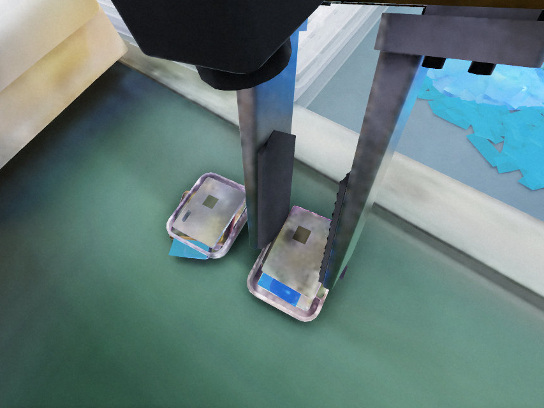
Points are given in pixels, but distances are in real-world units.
[request] How far is the point at 296,392 away from the point at 152,221?
[reply] Approximately 121 mm.
[request] How far is the point at 183,333 away from the point at 166,280?
[reply] Approximately 30 mm.
[request] How far is the point at 231,386 away from the point at 402,106?
[reply] Approximately 132 mm.
[request] Which sits further from the lens, the point at 402,106 or the point at 296,392?
[reply] The point at 296,392, by depth.
[request] Please tell me whether the point at 231,386 or the point at 166,280 is farther from the camera.
[reply] The point at 166,280.
